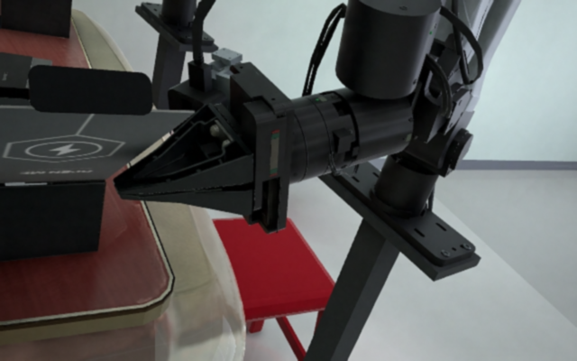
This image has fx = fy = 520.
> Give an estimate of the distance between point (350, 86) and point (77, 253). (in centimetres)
It comes to 25.9 centimetres.
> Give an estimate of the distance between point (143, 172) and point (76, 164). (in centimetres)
It comes to 5.0 centimetres.
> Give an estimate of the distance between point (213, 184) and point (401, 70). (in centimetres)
It comes to 13.7 centimetres.
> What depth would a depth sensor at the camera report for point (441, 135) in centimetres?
51.3 centimetres from the camera.
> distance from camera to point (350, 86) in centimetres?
34.0 centimetres from the camera.
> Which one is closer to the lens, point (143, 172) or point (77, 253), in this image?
It's point (143, 172).
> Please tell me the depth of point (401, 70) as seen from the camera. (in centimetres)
Approximately 32.5 centimetres.
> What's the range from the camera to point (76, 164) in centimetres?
Roughly 33.4 centimetres.
